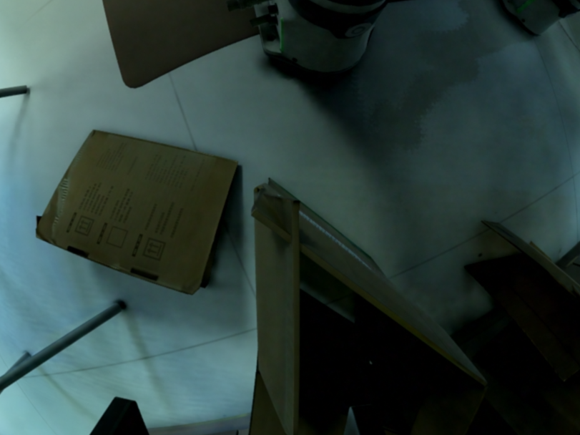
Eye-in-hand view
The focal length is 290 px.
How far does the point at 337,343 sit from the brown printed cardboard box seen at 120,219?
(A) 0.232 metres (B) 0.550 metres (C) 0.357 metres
C

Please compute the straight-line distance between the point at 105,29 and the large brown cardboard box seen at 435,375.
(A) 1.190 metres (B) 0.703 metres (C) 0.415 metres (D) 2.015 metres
B

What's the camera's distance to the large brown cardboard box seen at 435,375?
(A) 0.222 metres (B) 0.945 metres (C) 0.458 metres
A

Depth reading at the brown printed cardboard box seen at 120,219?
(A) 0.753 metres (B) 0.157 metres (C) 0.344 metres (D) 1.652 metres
C

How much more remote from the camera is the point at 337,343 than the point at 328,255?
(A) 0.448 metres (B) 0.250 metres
B

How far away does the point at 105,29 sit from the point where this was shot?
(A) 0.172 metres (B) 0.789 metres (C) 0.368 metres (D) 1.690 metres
C

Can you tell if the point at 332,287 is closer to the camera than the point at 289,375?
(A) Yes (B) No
B

